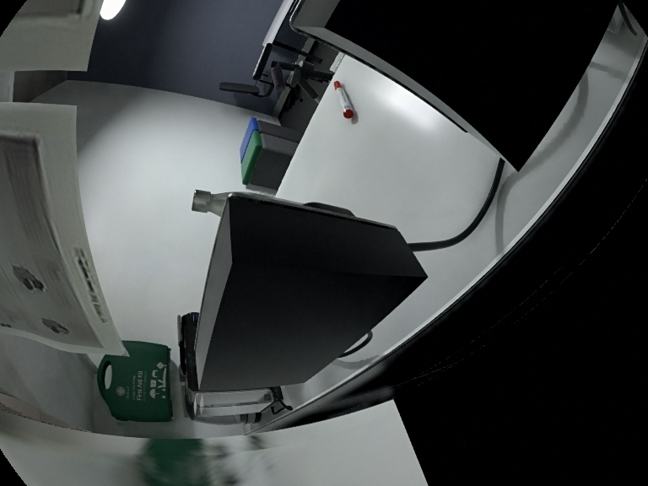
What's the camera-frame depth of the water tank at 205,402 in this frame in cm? Around 50.2cm
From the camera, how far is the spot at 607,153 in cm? Around 15.3cm
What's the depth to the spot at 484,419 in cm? Around 86.3cm
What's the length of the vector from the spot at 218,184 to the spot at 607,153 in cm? Around 228.4cm
